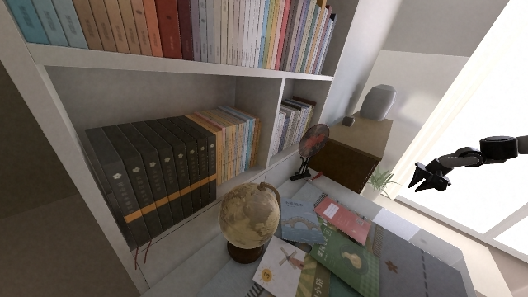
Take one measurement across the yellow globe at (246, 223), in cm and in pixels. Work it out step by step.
Real size ≈ 17.6 cm
Endpoints: (218, 223), (278, 223)
Size in pixels = 278 - 218 = 60 px
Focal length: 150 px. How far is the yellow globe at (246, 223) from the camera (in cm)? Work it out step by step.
Depth = focal length · real size / size in pixels = 150 · 17.6 / 60 = 44.0 cm
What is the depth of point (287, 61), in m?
0.511
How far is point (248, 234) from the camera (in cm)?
41.4
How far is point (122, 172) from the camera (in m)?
0.268
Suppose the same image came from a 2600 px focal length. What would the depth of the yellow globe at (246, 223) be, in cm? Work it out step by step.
Depth = focal length · real size / size in pixels = 2600 · 17.6 / 60 = 762.7 cm
